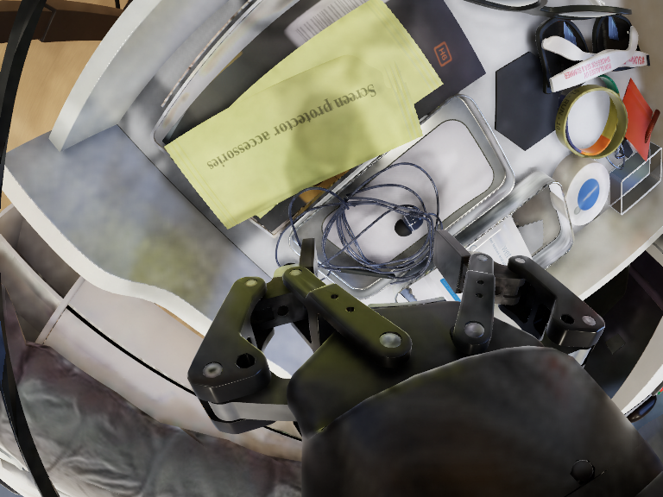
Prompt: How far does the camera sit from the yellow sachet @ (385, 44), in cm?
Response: The estimated depth of the yellow sachet @ (385, 44) from the camera is 11.9 centimetres.

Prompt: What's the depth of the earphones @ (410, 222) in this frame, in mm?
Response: From the lens, the earphones @ (410, 222) is about 185 millimetres away.

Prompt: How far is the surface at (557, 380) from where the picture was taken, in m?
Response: Measured from the camera, the surface at (557, 380) is 0.033 metres away.

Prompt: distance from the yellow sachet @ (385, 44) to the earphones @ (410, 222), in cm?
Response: The direct distance between the yellow sachet @ (385, 44) and the earphones @ (410, 222) works out to 11.0 centimetres.

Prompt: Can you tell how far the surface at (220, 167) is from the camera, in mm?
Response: The camera is separated from the surface at (220, 167) by 144 millimetres.

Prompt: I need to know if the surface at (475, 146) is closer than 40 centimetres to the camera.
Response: Yep.

